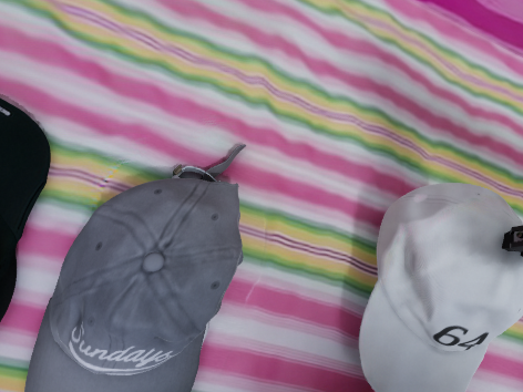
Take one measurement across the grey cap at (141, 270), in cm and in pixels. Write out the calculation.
Actual span: about 14.3 cm
Endpoints: (73, 243), (221, 302)
Apparent span = sqrt((221 - 73)^2 + (302 - 243)^2) = 159 px
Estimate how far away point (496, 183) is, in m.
0.52
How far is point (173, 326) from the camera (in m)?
0.24
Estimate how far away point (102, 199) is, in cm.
34.2
